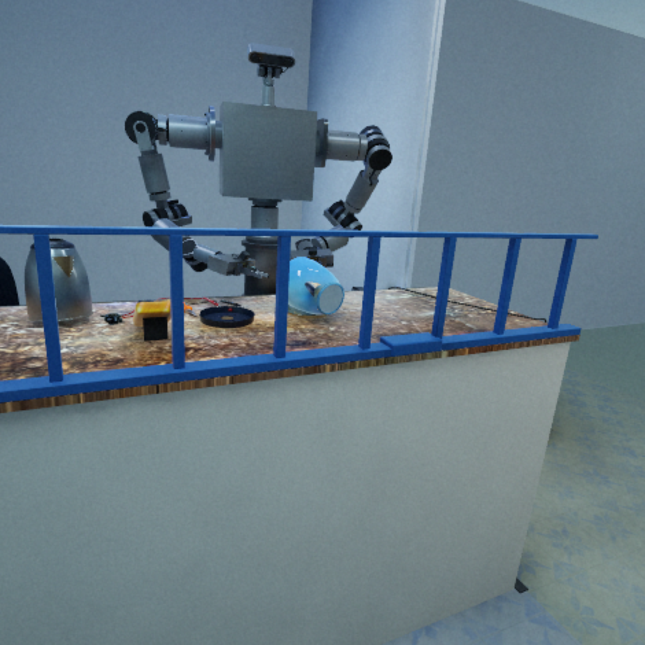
<question>Report the depth value at the yellow digital multimeter near (157, 314). Use m. Just the number.</question>
<answer>1.2</answer>
<question>in the picture how much farther away point (490, 321) is than point (155, 475)
Use m. Just the number.</question>
<answer>0.5</answer>
<question>So how far away from us is the black round base plate near (205, 314) in this picture? Use m. Just the number.</question>
<answer>1.4</answer>
<question>What's the 3D distance point (161, 334) to the black round base plate near (205, 314)? Use m. Just the number.</question>
<answer>0.2</answer>
